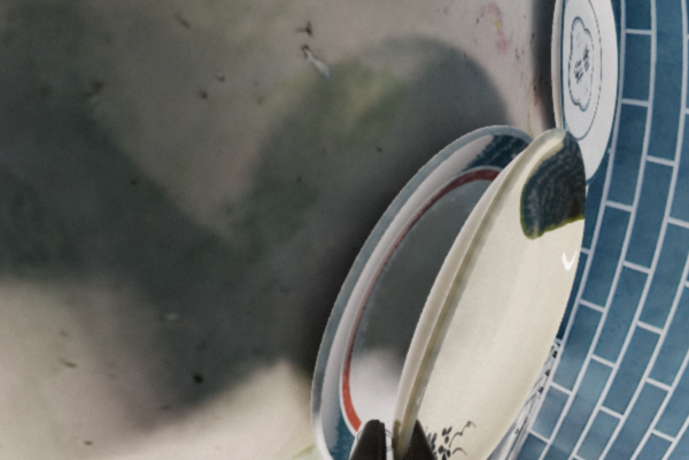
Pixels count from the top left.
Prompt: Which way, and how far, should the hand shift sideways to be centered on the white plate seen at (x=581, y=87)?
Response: right 14cm

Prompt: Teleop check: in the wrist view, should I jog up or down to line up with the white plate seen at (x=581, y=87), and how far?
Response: up 10cm

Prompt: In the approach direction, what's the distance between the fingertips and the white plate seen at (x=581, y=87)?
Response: roughly 20cm

